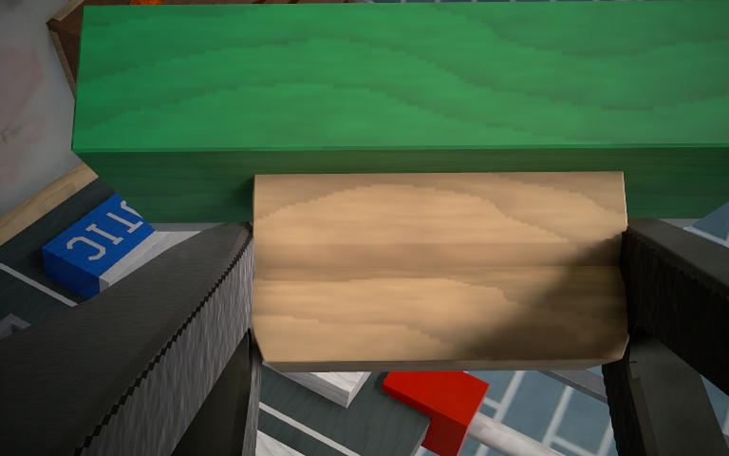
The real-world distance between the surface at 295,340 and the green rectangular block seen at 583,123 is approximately 3.6 centimetres.
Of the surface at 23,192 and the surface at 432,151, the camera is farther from the surface at 23,192.
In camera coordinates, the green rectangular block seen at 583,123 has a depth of 8.2 centimetres.
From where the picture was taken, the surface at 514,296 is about 8.6 centimetres away.
